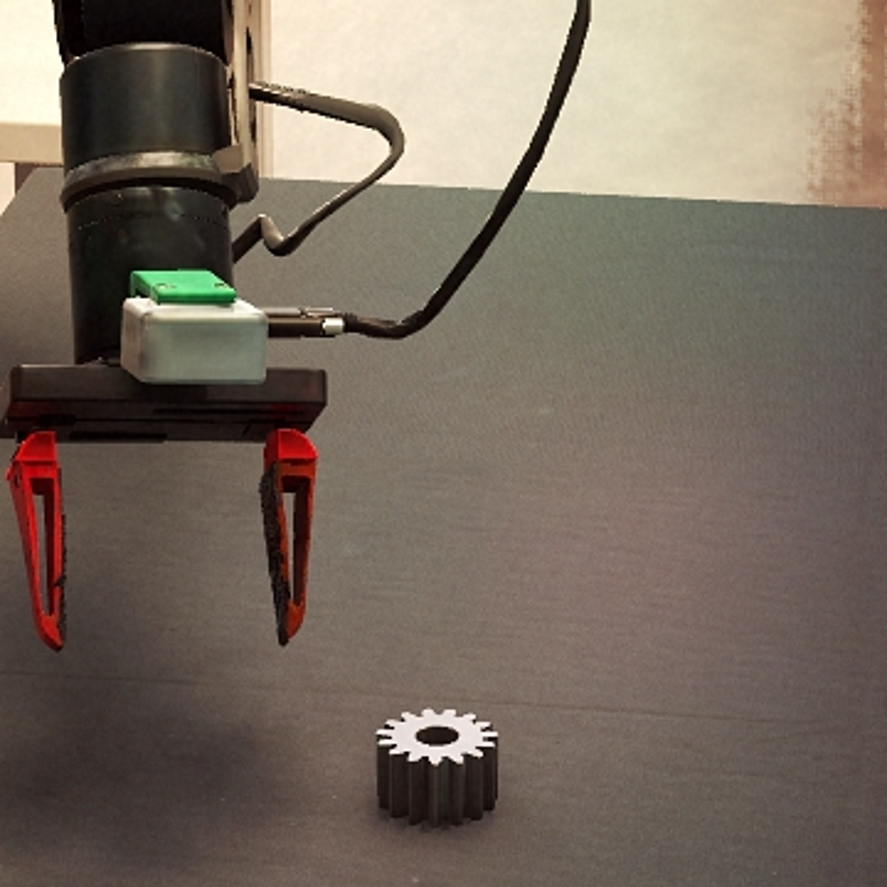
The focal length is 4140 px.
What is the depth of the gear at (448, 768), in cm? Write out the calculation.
Real size ≈ 4.2 cm
Opposite edges: (376, 768), (497, 768)
Apparent size = 497 − 376 = 121 px
Distance = focal length × real size / apparent size = 4140 × 4.2 / 121 = 143.7 cm
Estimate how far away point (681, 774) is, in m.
1.469
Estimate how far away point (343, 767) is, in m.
1.478
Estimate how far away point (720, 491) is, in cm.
169.8
